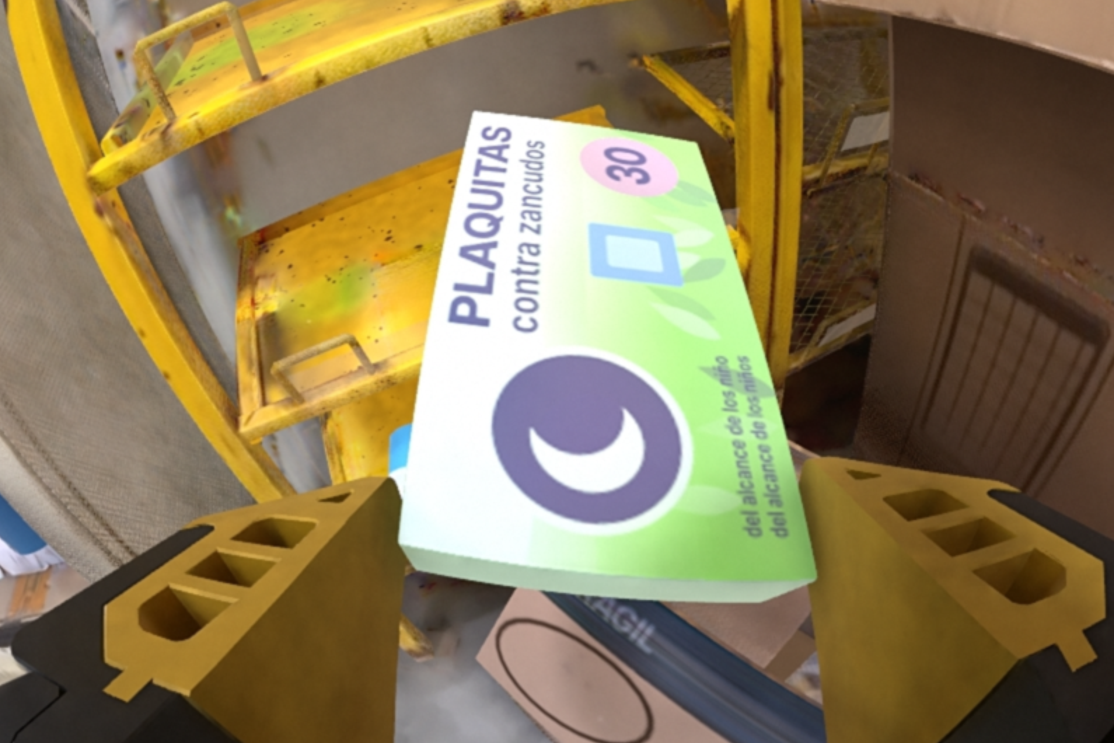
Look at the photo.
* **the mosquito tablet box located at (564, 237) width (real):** 7 centimetres.
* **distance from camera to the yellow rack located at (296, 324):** 31 centimetres.
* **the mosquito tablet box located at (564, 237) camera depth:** 13 centimetres.
